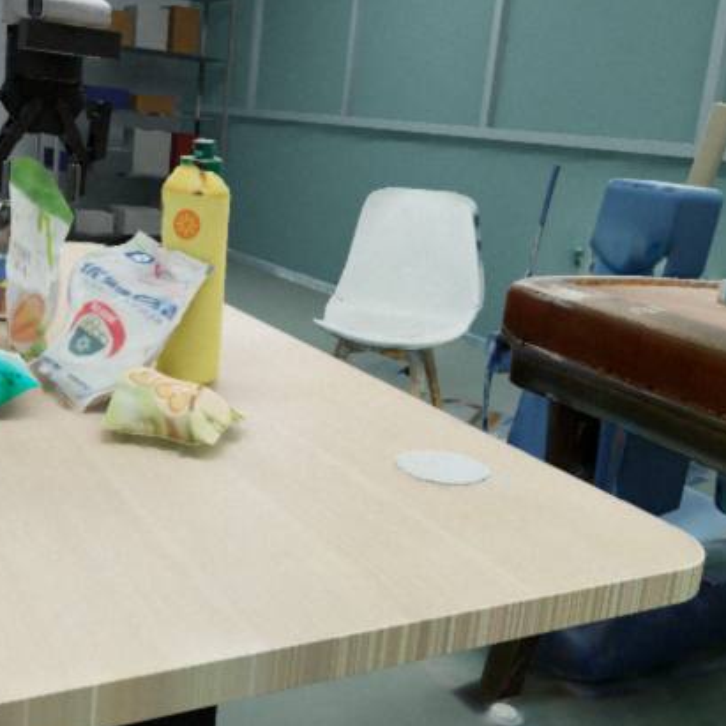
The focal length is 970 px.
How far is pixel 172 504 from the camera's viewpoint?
64.5cm

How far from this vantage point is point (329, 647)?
19.94 inches

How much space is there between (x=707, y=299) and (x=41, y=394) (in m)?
1.15

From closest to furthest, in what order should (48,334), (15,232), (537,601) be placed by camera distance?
(537,601) < (15,232) < (48,334)

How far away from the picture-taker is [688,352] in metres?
1.32

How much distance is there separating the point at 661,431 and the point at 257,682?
1.02m

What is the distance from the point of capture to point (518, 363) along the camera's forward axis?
5.238 feet

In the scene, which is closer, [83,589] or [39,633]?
[39,633]

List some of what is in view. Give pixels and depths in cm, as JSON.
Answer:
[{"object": "green snack bag", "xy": [170, 414], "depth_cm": 74.7}, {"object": "white chair", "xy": [412, 343], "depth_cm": 263.6}, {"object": "white round disc", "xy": [444, 467], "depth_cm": 77.9}]

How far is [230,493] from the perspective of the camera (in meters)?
0.68

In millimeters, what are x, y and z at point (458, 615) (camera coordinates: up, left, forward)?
(-140, -52, 551)

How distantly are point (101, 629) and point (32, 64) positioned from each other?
607 millimetres

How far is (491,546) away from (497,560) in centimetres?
2.1

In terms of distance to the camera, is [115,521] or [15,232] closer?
[115,521]

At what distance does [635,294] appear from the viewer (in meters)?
1.58

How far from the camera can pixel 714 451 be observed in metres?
1.32

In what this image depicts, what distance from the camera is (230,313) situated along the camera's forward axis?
128.4 cm

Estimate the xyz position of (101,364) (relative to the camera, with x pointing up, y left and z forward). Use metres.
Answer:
(-0.002, 0.230, 0.840)
